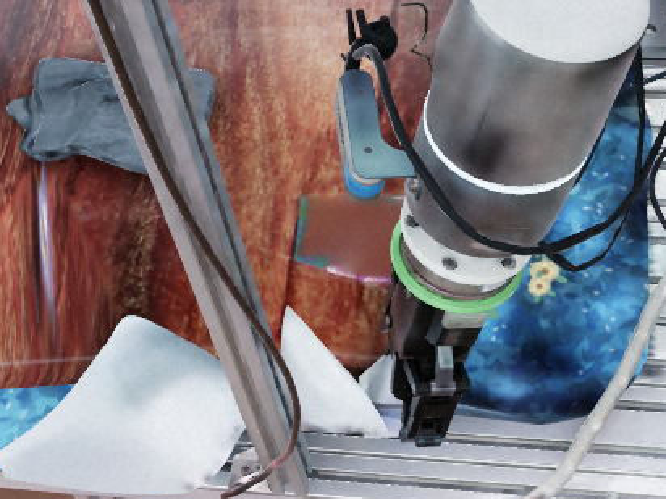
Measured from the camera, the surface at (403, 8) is 139 centimeters away.
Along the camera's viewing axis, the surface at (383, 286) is 121 centimeters out.
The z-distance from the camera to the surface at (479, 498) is 109 centimeters.
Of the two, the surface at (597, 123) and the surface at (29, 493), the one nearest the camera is the surface at (597, 123).
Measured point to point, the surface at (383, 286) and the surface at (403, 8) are 32 centimeters apart.
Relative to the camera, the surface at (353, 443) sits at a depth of 113 centimeters.
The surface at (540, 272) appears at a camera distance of 120 centimeters.
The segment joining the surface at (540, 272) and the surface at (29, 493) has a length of 104 centimeters.
